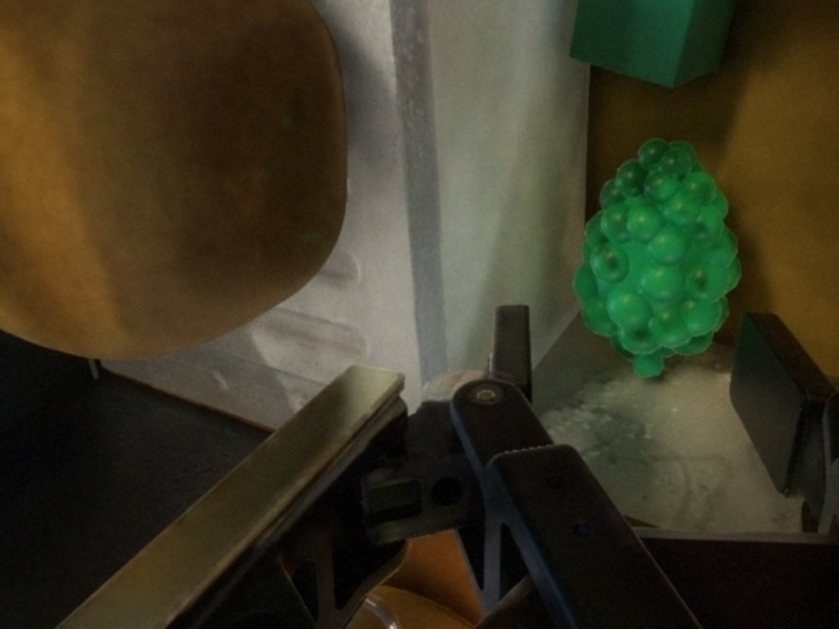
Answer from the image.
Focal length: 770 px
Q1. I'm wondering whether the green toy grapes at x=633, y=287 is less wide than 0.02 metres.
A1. no

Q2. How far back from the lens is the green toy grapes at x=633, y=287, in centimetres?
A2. 19.8

